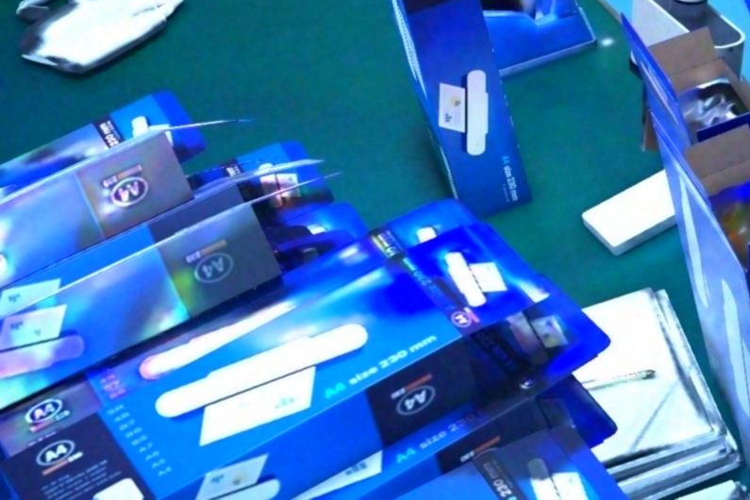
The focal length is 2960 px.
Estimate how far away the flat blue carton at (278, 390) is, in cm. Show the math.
Physical size: about 14.2 cm
Edges: (248, 331), (326, 480)
Size in the image = sqrt((326 - 248)^2 + (480 - 331)^2) = 168 px
Distance from the camera = focal length * physical size / size in the image = 2960 * 14.2 / 168 = 250.2 cm
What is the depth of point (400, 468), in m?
2.338
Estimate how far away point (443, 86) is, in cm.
287.0
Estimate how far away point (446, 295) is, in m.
2.382
